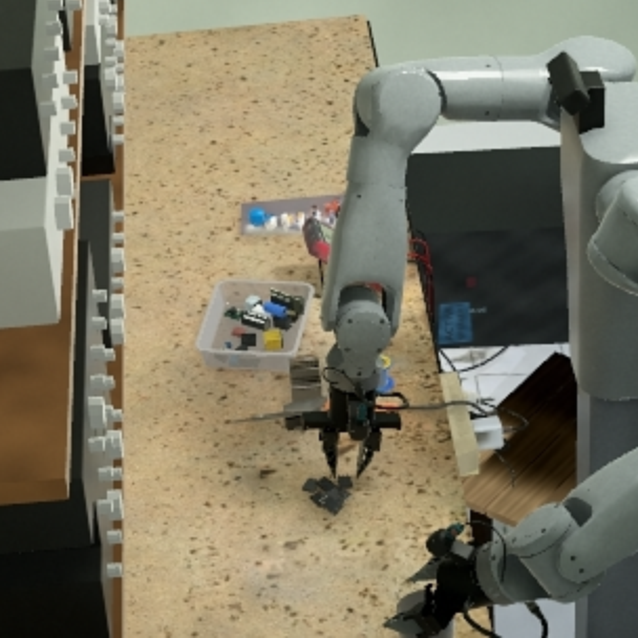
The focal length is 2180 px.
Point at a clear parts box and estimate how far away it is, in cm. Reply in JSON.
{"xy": [221, 334], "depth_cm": 353.6}
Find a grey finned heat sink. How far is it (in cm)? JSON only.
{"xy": [303, 395], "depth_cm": 332.0}
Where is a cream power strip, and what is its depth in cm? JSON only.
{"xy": [469, 452], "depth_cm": 323.8}
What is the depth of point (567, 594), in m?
2.493
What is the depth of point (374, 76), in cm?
303.1
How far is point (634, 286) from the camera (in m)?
2.727
